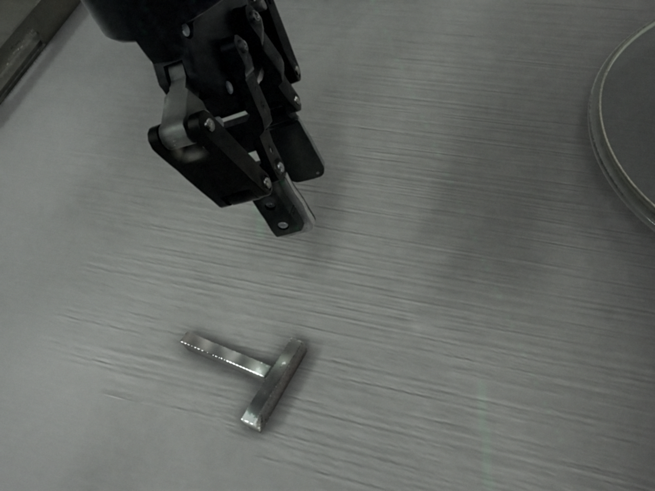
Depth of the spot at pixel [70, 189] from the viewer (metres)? 0.549
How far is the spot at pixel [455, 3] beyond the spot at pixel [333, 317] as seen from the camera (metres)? 0.167
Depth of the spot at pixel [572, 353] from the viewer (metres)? 0.421
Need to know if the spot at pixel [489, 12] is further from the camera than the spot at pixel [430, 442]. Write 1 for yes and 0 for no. 1
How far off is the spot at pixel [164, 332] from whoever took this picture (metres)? 0.464
